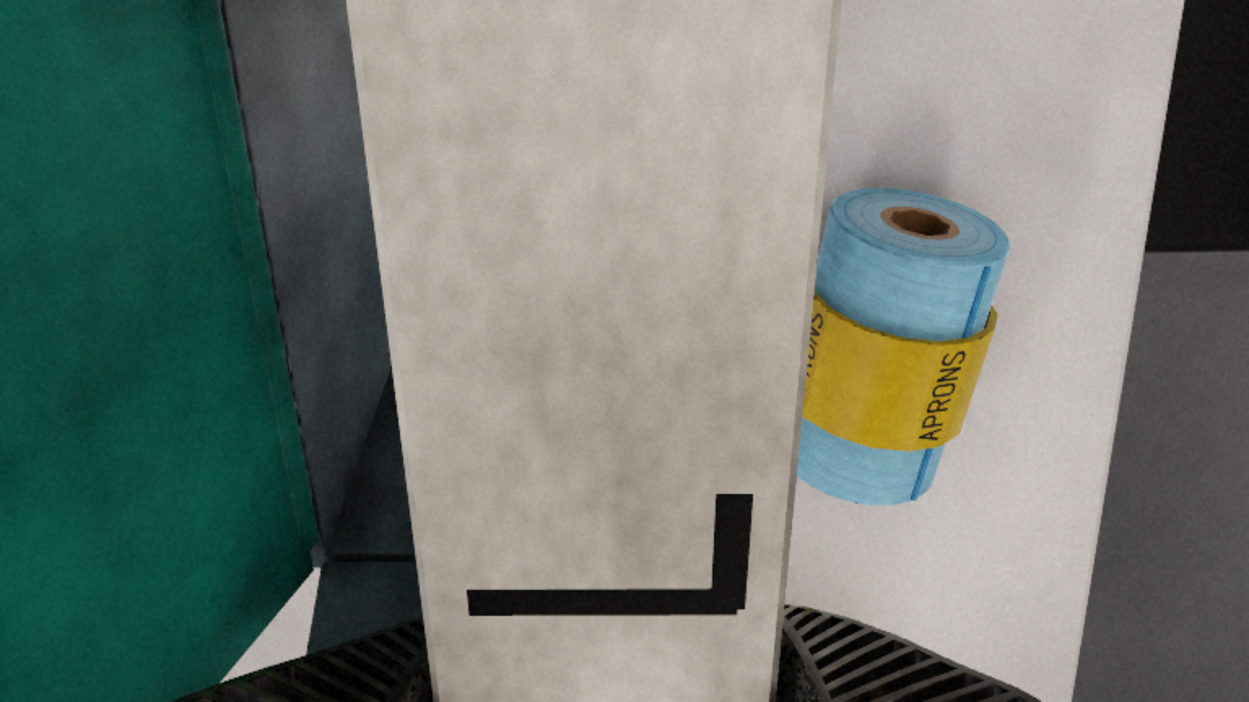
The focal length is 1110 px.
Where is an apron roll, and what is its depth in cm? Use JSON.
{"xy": [867, 257], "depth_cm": 39.9}
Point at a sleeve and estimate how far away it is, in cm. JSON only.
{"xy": [851, 402], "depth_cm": 42.0}
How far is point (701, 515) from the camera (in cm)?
12.6
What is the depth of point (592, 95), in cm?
10.1
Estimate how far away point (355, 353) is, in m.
0.26
